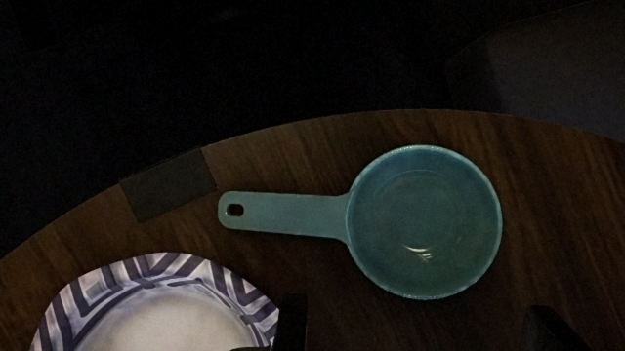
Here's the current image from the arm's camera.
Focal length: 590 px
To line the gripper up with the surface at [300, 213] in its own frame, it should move 4 centimetres to the left and 1 centimetre down.
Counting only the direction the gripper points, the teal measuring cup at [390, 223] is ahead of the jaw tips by 18 centimetres.
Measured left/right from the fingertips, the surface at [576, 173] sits 13 centimetres to the right.
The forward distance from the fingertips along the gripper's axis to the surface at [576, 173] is 20 centimetres.
